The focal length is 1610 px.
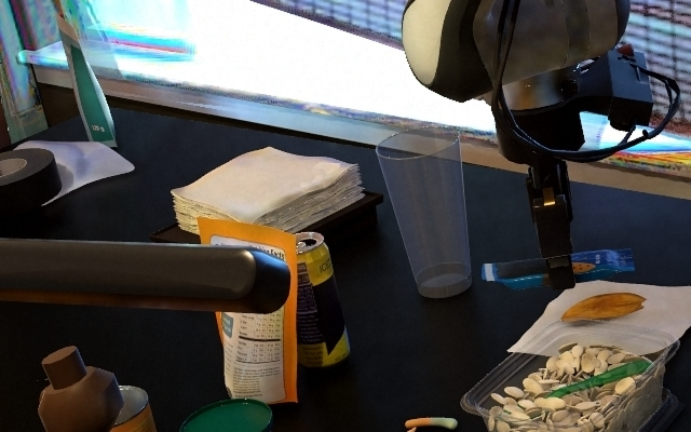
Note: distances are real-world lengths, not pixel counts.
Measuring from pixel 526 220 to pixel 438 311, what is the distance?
0.239 metres

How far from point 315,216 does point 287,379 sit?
16.58 inches

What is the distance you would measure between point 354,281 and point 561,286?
1.567 ft

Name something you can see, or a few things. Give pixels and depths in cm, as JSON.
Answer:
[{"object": "tall clear cup", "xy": [428, 165], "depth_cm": 172.8}, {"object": "white seeds", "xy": [585, 363], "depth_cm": 149.8}, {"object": "snack packet", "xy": [593, 270], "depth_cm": 145.4}, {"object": "black tray", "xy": [362, 214], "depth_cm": 202.7}, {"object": "green white tall pouch", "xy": [87, 104], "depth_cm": 252.9}]

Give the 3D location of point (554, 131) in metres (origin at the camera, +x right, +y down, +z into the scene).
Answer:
(0.180, -0.073, 1.391)

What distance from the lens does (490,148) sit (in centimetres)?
299.4

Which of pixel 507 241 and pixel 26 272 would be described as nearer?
pixel 26 272

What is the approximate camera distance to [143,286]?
75.3cm

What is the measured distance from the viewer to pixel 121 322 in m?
1.919

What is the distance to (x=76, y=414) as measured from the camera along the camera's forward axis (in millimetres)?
762

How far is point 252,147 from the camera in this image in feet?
7.938

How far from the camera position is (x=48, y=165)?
236.0 cm

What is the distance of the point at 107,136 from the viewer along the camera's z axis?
2.541m

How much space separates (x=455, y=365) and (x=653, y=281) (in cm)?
25.1

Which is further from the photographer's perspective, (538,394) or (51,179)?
(51,179)

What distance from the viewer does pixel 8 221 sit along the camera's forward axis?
2.328 metres

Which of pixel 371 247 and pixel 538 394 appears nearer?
pixel 538 394

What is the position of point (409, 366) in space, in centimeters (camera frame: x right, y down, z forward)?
(6.6, 15.6, 166.9)
